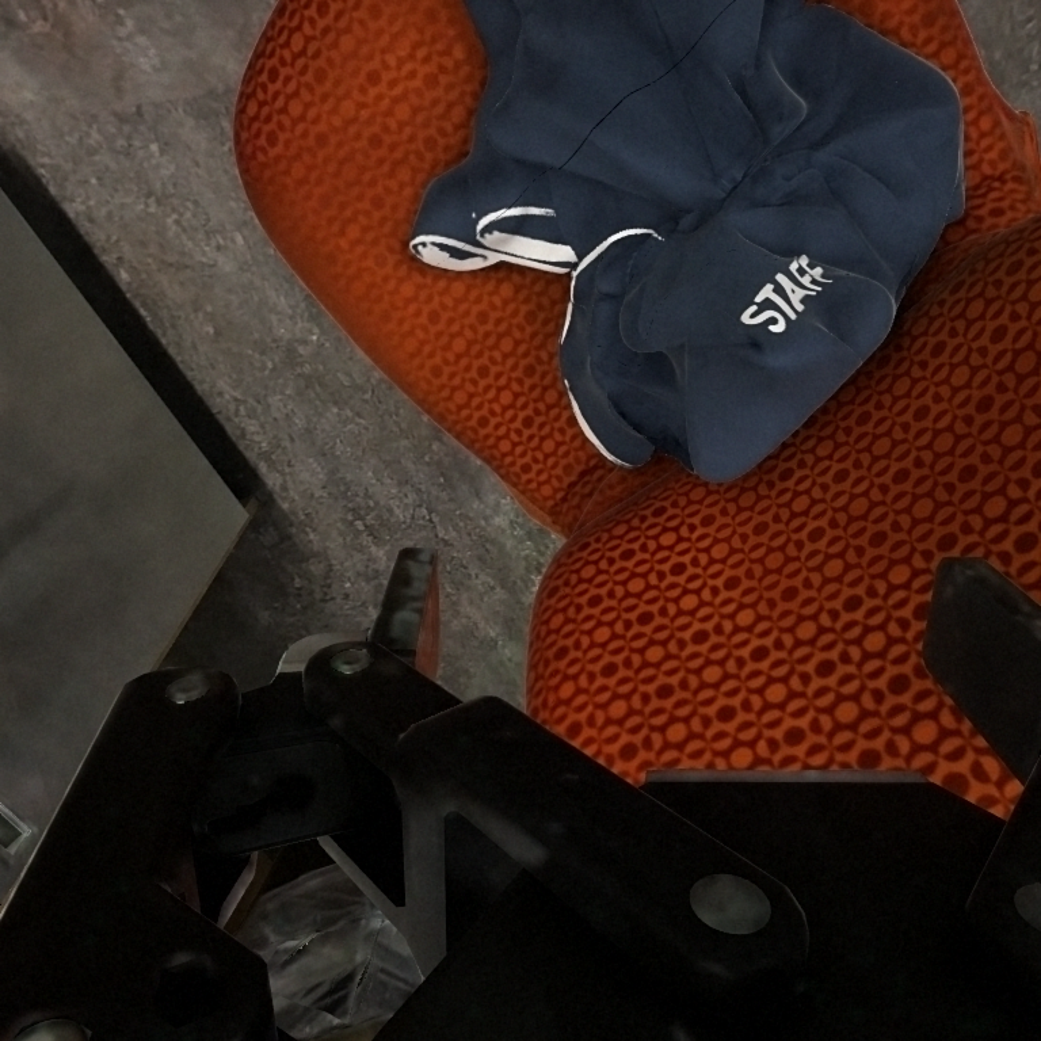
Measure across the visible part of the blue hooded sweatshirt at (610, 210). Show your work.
Real size ≈ 33.9 cm
Edges: (442, 173), (913, 278)
Size in the image = √((913 - 442)² + (278 - 173)²) = 483 px
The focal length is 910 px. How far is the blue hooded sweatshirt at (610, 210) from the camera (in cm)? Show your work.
Depth = focal length · real size / size in the image = 910 · 33.9 / 483 = 63.9 cm
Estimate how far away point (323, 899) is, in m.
1.432
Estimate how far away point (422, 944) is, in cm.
10.1
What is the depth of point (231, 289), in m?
1.271
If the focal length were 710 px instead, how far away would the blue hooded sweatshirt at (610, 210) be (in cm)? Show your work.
Depth = focal length · real size / size in the image = 710 · 33.9 / 483 = 49.8 cm
